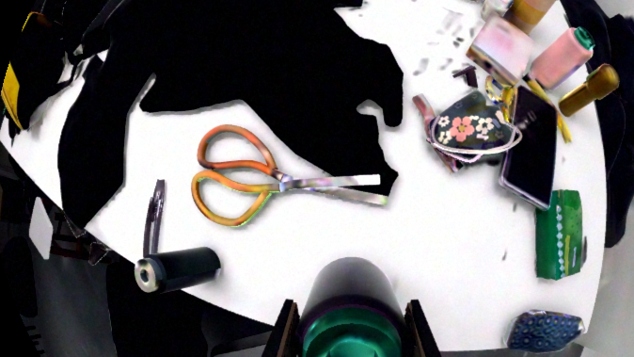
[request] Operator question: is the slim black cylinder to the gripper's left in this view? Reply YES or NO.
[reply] YES.
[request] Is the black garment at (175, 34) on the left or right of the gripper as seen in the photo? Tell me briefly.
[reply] Left for the black garment at (175, 34).
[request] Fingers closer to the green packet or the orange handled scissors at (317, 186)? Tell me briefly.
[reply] Go with the orange handled scissors.
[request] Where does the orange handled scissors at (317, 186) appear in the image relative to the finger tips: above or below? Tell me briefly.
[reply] In the image, the orange handled scissors at (317, 186) is above the finger tips.
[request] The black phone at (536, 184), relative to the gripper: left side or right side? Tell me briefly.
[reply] Right, judging by the image.
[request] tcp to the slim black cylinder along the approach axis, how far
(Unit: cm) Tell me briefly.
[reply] The slim black cylinder is 5.6 centimetres ahead.
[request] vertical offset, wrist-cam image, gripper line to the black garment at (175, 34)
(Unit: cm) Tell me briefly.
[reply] Looks like 25.5 centimetres up.
